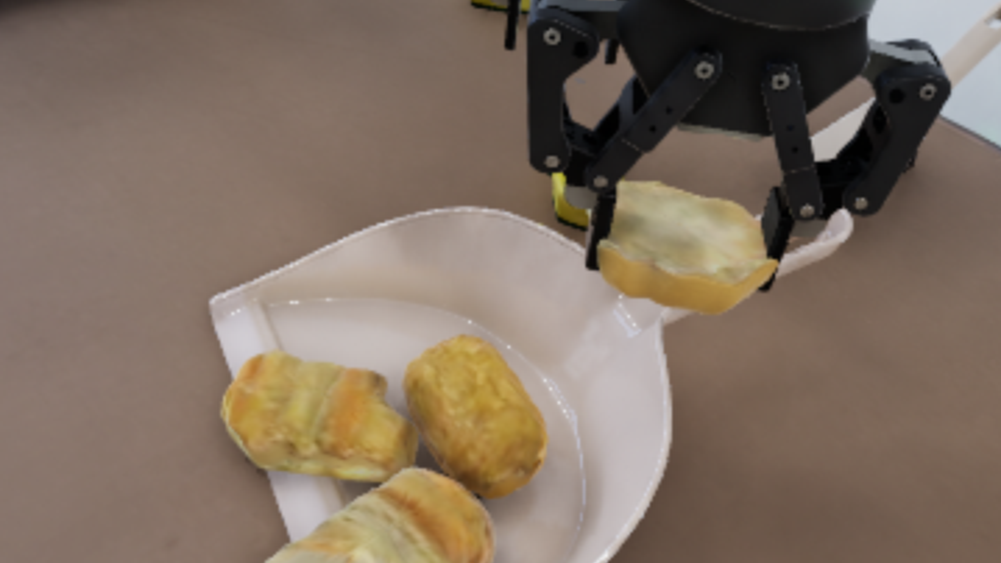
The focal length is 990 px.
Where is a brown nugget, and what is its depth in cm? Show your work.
Pixel: (489, 397)
Endpoints: (430, 346), (520, 487)
Apparent span = √((520 − 430)² + (487 − 346)²) = 167 px
Physical span ≈ 7.6 cm
Depth = focal length × physical span / apparent span = 990 × 7.6 / 167 = 45.1 cm
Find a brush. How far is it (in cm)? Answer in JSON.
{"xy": [980, 32], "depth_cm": 70.5}
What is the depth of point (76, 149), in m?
0.57
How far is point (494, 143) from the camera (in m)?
0.64
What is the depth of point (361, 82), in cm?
66.7
